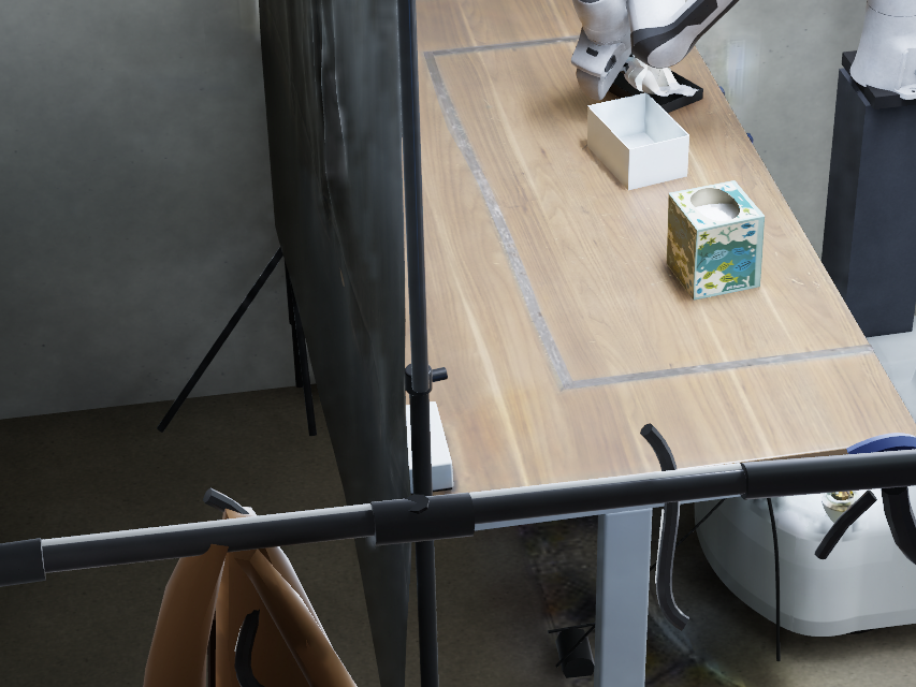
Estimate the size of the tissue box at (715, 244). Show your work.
Real span ≈ 16.9 cm
Opposite edges: (705, 185), (725, 293)
Span in pixels = sqrt((725 - 705)^2 + (293 - 185)^2) = 110 px
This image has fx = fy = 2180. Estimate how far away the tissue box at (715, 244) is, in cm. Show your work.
Distance from the camera = focal length * real span / span in pixels = 2180 * 16.9 / 110 = 334.9 cm
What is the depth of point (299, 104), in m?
3.699
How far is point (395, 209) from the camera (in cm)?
263.4
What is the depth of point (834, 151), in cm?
400.2
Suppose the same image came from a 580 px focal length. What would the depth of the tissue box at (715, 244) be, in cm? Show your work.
Distance from the camera = focal length * real span / span in pixels = 580 * 16.9 / 110 = 89.1 cm
